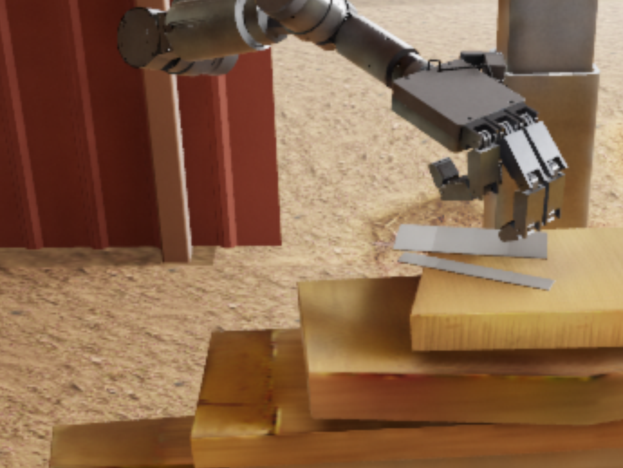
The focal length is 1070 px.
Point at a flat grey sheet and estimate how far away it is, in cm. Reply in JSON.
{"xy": [537, 241], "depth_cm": 115.0}
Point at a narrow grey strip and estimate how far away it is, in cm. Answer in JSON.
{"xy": [439, 266], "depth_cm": 109.4}
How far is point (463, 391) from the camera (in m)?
1.016
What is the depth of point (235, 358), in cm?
112.5
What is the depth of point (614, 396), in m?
1.035
